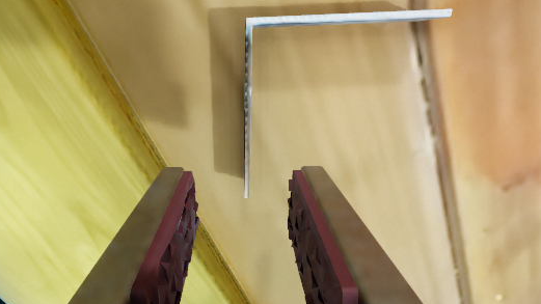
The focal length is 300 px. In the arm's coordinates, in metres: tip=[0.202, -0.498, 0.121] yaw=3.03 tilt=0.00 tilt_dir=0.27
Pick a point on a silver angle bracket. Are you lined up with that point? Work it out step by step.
Silver angle bracket: pixel (292, 21)
Going straight down, the gripper lands at: (242, 134)
Error right in the picture: about 0.017 m
Error up in the picture: about 0.041 m
Picture right, in the arm's axes = (cos(yaw), sin(yaw)) = (cos(3.03), sin(3.03)) = (-0.994, 0.111)
Picture up, in the arm's axes = (-sin(yaw), cos(yaw)) = (-0.111, -0.994)
Move = error right * picture right + error up * picture up = 0.017 * (-0.994, 0.111) + 0.041 * (-0.111, -0.994) = (-0.021, -0.039) m
Goal = tip + move = (0.202, -0.498) + (-0.021, -0.039) = (0.181, -0.537) m
Length of the move = sqrt((-0.021)^2 + (-0.039)^2) = 0.044 m
Lined up (within 0.02 m)? 0.044 >= 0.02, so no
